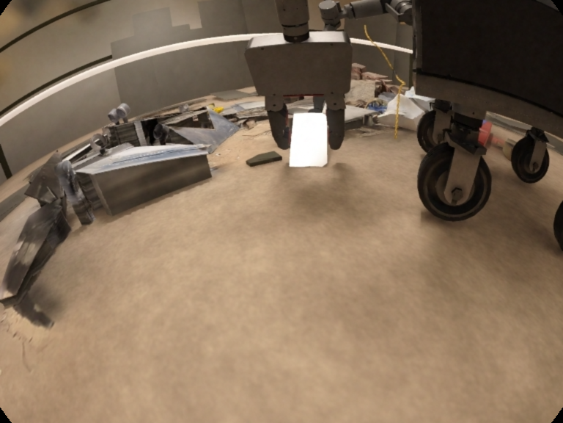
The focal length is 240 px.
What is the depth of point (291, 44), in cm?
30.4
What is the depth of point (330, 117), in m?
0.458
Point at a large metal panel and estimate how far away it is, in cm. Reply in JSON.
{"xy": [101, 166], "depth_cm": 47.6}
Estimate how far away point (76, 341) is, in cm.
21.5
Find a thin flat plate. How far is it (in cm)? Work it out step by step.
Location: (308, 133)
Opposite edges: (291, 140), (326, 140)
Apparent span = 326 - 291 = 35 px
Actual span ≈ 9.7 cm
Distance = focal length · actual span / apparent span = 240 · 9.7 / 35 = 66.5 cm
